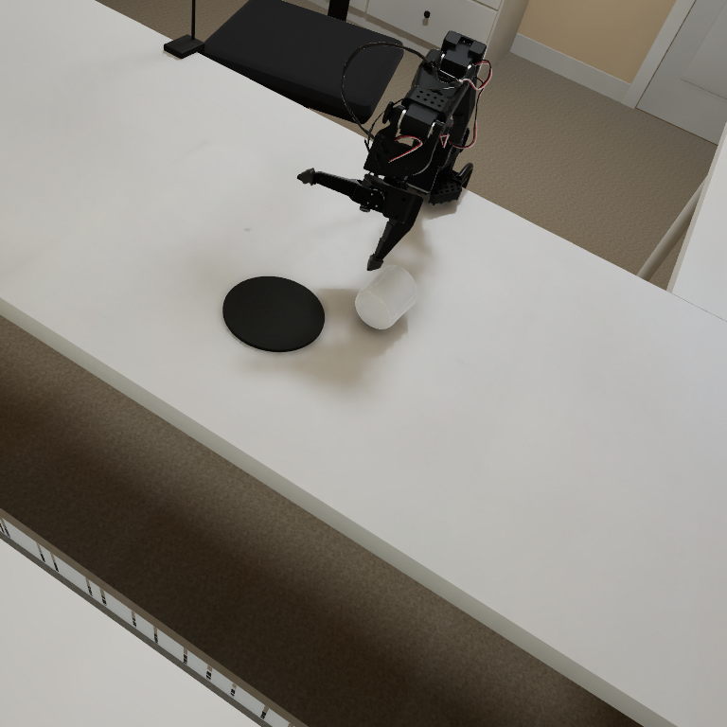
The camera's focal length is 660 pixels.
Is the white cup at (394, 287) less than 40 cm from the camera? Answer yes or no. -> no
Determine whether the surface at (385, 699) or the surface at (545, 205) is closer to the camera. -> surface at (385, 699)
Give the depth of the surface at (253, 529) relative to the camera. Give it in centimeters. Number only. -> 140
